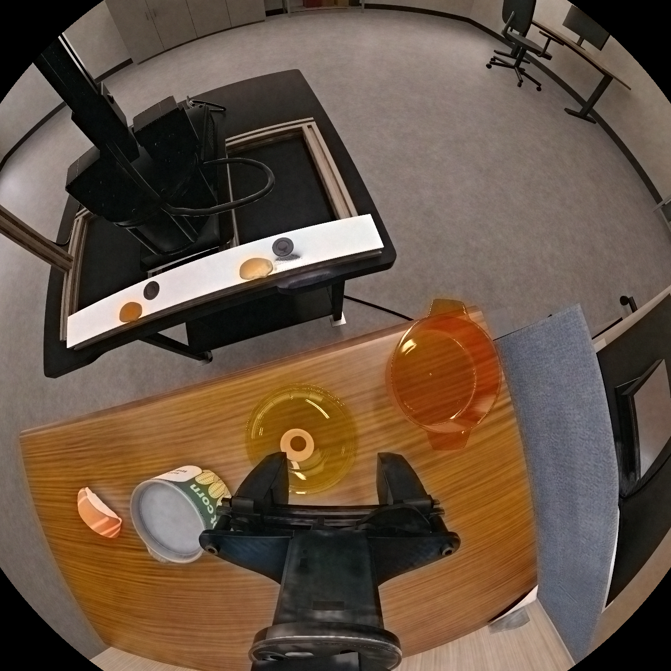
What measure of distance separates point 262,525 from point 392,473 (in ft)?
0.213

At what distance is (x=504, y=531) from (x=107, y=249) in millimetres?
576

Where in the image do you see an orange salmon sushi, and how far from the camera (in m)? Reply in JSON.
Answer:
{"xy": [103, 522], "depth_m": 0.161}

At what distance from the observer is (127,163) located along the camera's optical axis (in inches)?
5.22

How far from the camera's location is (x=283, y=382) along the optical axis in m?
0.215

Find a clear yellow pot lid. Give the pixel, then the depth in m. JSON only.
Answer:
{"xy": [315, 455], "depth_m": 0.187}

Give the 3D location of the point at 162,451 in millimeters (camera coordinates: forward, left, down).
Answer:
(199, 151, 102)

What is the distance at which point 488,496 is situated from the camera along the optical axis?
192 millimetres

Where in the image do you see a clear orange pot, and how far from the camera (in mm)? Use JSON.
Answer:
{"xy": [423, 374], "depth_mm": 214}

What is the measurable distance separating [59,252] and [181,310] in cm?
23.2

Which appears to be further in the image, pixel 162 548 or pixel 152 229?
pixel 152 229

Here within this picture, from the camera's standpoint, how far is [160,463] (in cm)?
19.7

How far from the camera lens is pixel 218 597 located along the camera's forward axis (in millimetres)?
166

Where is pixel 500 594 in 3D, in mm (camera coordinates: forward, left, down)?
(163, -170, 266)

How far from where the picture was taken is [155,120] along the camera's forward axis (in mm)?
127

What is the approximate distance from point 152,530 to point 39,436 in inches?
9.55

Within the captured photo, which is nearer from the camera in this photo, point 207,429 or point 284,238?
point 207,429

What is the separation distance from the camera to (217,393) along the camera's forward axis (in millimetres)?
212

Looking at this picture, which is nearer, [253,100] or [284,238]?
[284,238]

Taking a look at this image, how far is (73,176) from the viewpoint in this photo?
0.118 m
